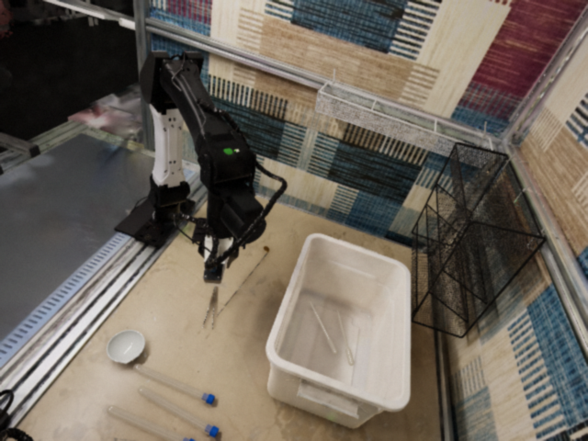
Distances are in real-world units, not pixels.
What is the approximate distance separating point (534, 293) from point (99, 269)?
2.940 ft

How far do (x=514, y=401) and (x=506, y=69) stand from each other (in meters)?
0.701

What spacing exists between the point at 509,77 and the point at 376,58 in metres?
0.312

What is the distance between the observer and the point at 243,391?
65.1 centimetres

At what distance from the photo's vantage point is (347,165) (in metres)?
1.051

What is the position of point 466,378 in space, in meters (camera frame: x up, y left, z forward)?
(-0.335, -0.366, 0.730)

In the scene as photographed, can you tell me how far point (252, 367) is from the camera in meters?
0.690

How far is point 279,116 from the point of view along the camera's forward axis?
102.0 centimetres

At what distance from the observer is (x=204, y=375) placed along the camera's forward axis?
659 millimetres

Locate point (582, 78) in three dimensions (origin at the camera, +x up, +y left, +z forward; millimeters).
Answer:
(278, -565, 673)

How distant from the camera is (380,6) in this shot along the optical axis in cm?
79.0

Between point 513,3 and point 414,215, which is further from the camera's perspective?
point 414,215

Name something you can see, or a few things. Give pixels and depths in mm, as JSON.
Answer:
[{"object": "white plastic storage bin", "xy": [338, 264], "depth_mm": 791}, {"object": "test tube", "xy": [188, 389], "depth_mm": 620}, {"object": "black wire mesh rack", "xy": [464, 213], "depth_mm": 609}, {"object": "white wire mesh basket", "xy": [412, 137], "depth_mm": 880}, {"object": "small white bowl", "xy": [133, 342], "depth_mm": 672}]

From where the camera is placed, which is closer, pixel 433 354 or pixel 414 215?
pixel 433 354

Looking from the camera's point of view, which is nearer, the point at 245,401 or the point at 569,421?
the point at 569,421

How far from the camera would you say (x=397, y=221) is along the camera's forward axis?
44.22 inches

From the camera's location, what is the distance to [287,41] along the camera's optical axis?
2.916 ft

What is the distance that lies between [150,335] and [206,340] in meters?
0.111
